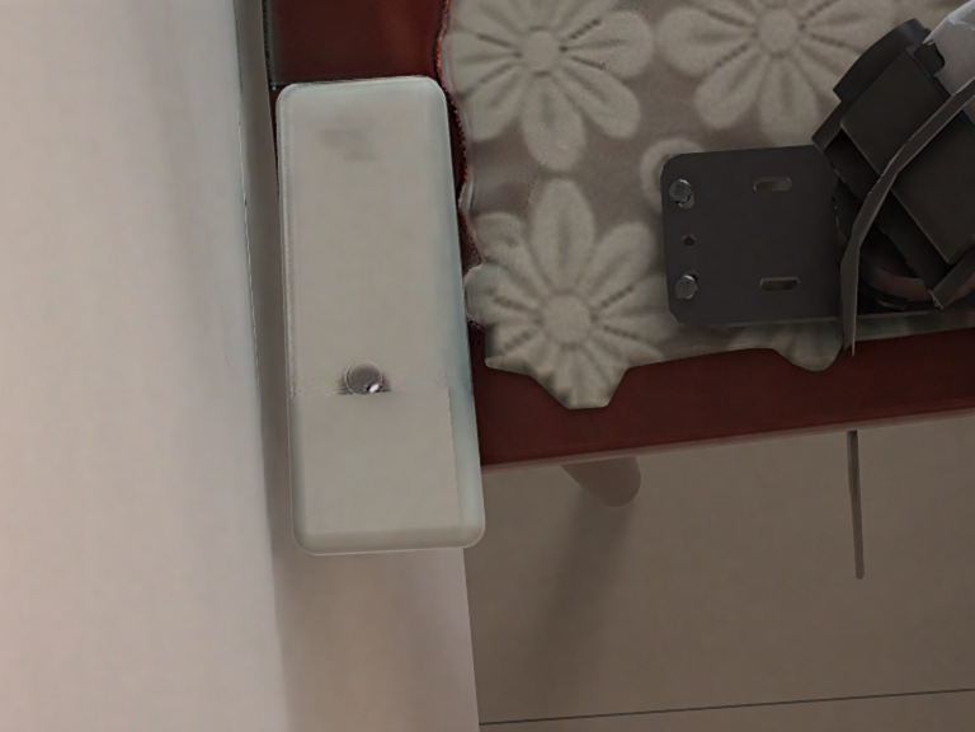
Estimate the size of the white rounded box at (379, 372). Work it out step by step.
Real span ~ 19.2 cm
Edge pixels: (363, 78), (389, 551)
Span in the image = sqrt((389 - 363)**2 + (551 - 78)**2) = 474 px
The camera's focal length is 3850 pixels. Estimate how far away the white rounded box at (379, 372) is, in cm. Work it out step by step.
Depth = focal length * real span / span in the image = 3850 * 19.2 / 474 = 155.9 cm
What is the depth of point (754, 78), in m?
1.567
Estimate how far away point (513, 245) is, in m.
1.567
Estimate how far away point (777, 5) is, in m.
1.570
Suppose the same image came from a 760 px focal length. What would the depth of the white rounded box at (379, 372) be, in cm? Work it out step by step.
Depth = focal length * real span / span in the image = 760 * 19.2 / 474 = 30.8 cm
